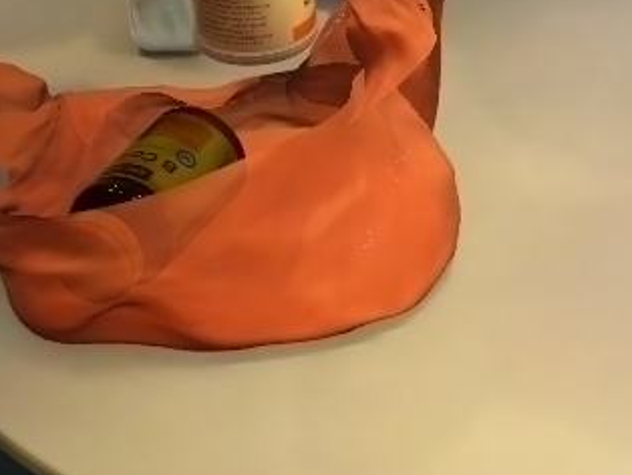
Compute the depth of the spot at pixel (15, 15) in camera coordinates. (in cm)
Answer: 229
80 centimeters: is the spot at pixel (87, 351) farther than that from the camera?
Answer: yep
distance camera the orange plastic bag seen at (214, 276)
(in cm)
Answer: 199
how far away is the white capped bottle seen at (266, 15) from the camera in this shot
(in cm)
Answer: 206
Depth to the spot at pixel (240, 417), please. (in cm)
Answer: 196
